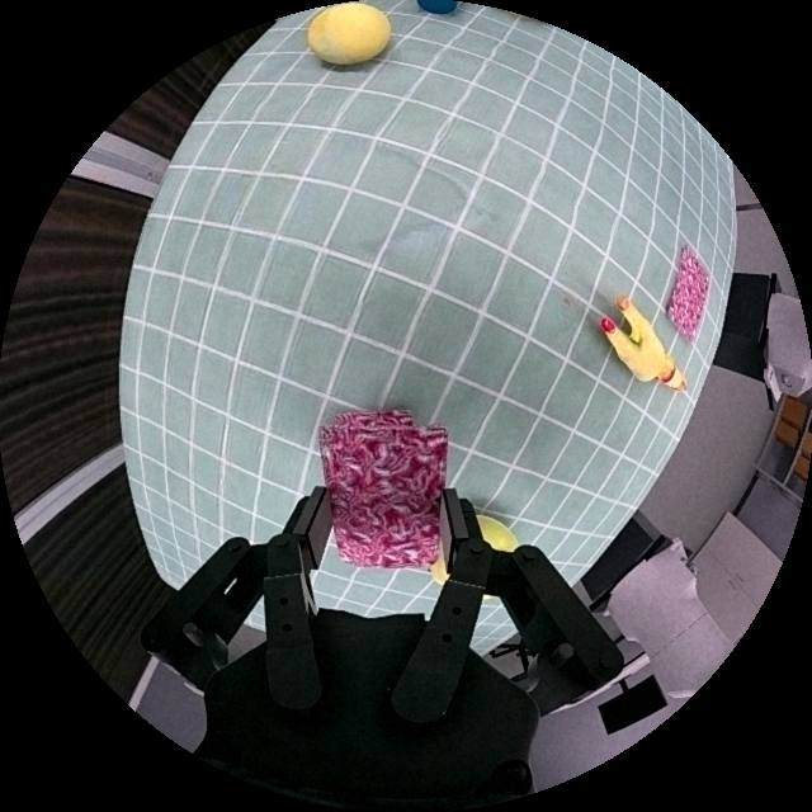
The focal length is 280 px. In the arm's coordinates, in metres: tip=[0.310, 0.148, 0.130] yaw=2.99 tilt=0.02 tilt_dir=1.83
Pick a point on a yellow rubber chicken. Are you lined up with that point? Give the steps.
Yellow rubber chicken: pixel (652, 362)
Spot straight below the gripper: (390, 441)
Gap right in the image ≈ 0.202 m
Gap up in the image ≈ 0.069 m
Image right, in the arm's axes = (cos(yaw), sin(yaw)) = (cos(2.99), sin(2.99)) = (-0.989, 0.151)
Image up, in the arm's axes = (-sin(yaw), cos(yaw)) = (-0.151, -0.989)
Move = gap right · image right + gap up · image up = 0.202 · (-0.989, 0.151) + 0.069 · (-0.151, -0.989) = (-0.210, -0.038) m
Goal = tip + move = (0.310, 0.148) + (-0.210, -0.038) = (0.100, 0.110) m
Distance to move = √((-0.210)² + (-0.038)²) = 0.213 m
Lined up (within 0.02 m)? 0.213 ≥ 0.02, so no
